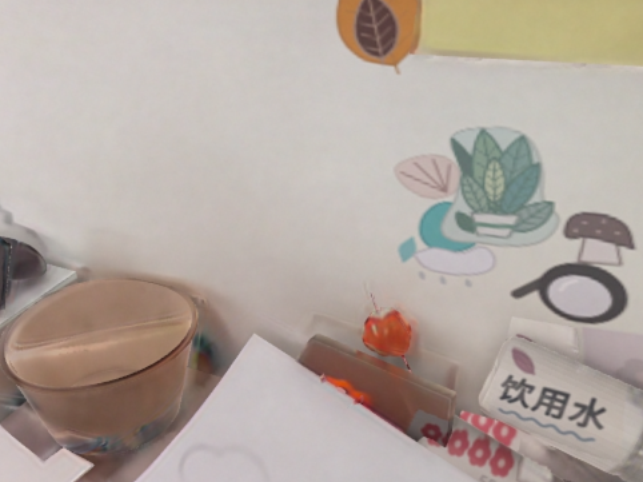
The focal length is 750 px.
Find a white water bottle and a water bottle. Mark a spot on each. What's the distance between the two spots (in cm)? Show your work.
White water bottle: pixel (588, 417), depth: about 49.4 cm
Water bottle: pixel (506, 479), depth: about 52.0 cm
Difference in the image plane: about 6.7 cm
Depth difference = 52.0 - 49.4 = 2.6 cm
Straight-line distance = sqrt(difference in the image plane^2 + depth difference^2) = sqrt(6.7^2 + 2.6^2) = 7.2 cm
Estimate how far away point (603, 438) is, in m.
0.49
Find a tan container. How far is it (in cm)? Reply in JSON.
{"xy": [96, 393], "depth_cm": 58.1}
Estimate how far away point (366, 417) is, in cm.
55.8
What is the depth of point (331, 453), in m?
0.53
